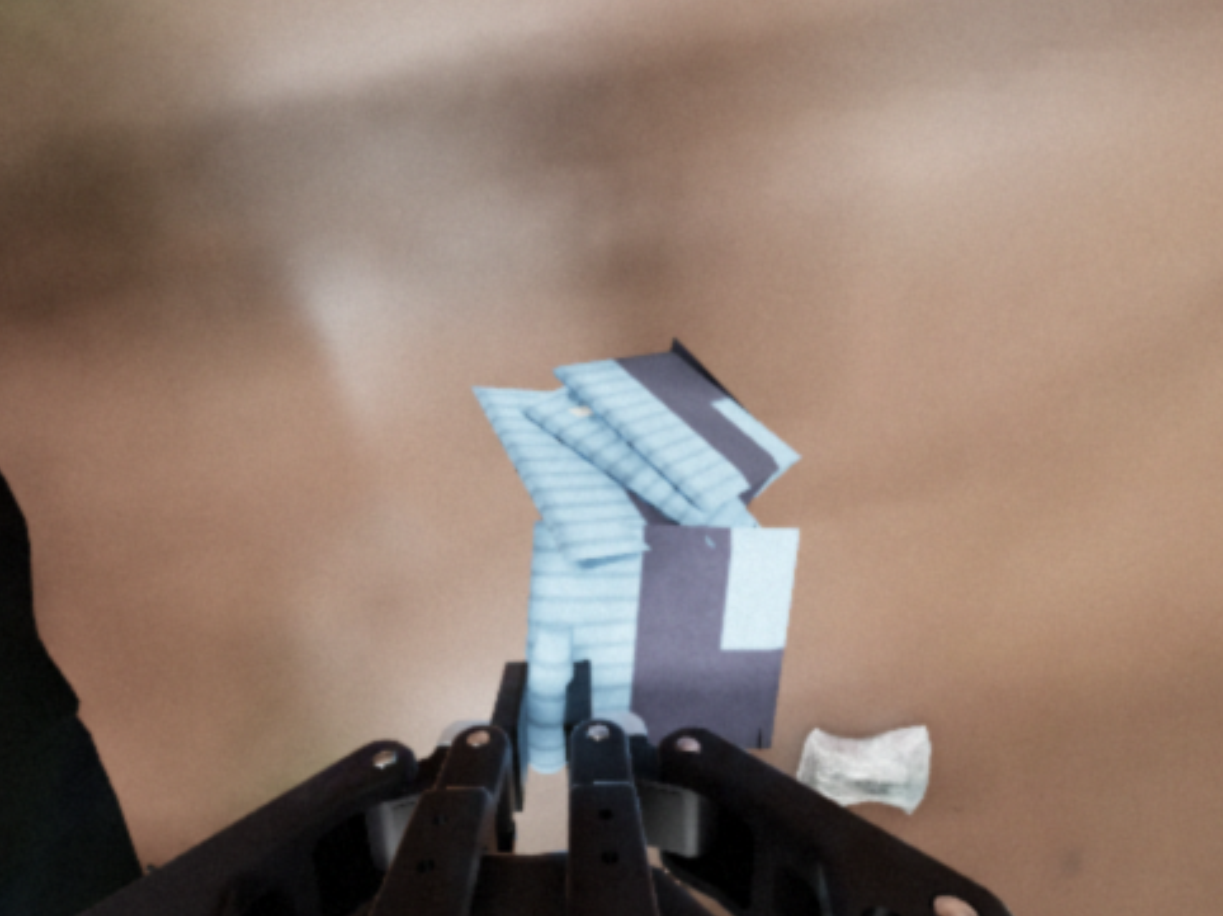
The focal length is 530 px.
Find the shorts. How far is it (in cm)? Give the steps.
Location: (645, 620)
Edge pixels: (530, 571), (799, 531)
Span in the image = sqrt((799 - 530)^2 + (571 - 531)^2) = 272 px
Real span: about 8.4 cm
Distance from the camera = focal length * real span / span in the image = 530 * 8.4 / 272 = 16.4 cm
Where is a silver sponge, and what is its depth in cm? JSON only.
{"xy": [841, 777], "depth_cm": 49.4}
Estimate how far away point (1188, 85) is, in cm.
40.4
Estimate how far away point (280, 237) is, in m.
0.418
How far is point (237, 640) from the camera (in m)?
0.489
